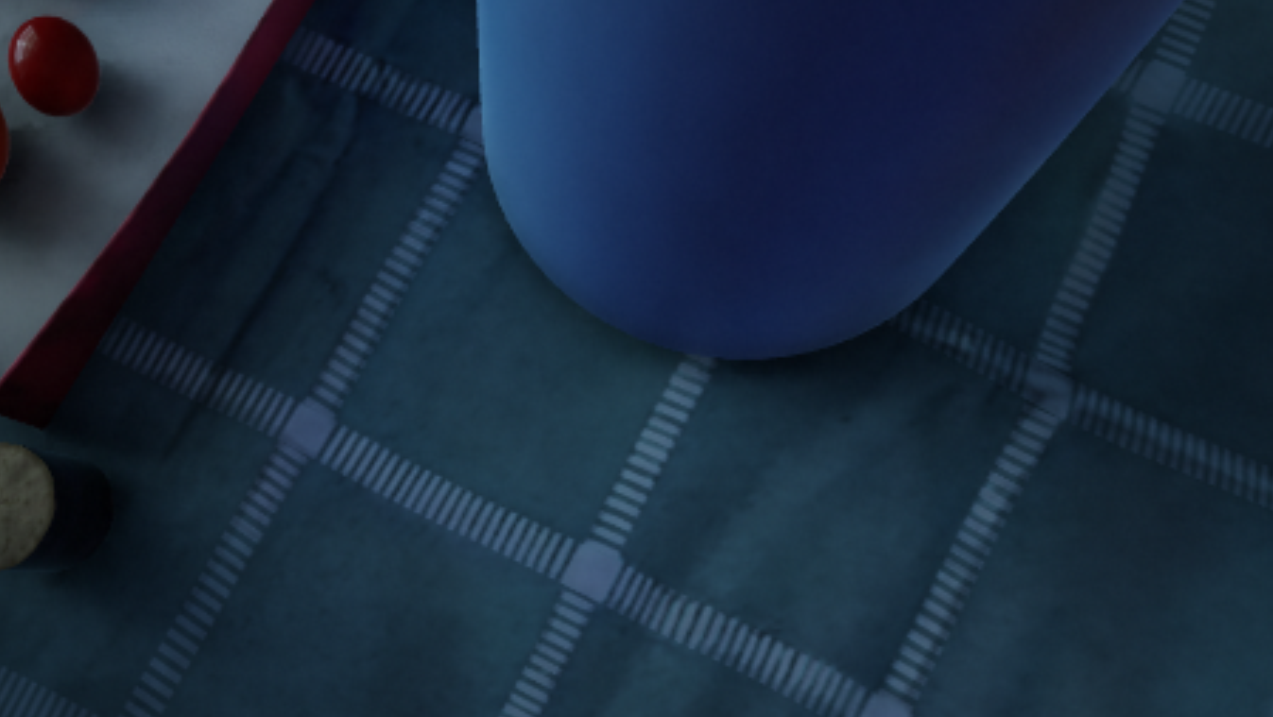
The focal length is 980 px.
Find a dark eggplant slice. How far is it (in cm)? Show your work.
Pixel: (1, 497)
Opposite edges: (24, 444), (24, 572)
Apparent size = 572 − 444 = 128 px
Actual size ≈ 3.3 cm
Depth = focal length × actual size ÷ apparent size = 980 × 3.3 ÷ 128 = 25.3 cm
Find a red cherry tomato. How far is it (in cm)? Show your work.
Pixel: (72, 83)
Opposite edges: (53, 17), (53, 115)
Apparent size = 115 − 17 = 98 px
Actual size ≈ 2.7 cm
Depth = focal length × actual size ÷ apparent size = 980 × 2.7 ÷ 98 = 27.0 cm
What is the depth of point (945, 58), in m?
0.141
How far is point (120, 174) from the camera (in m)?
0.298
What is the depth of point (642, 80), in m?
0.167
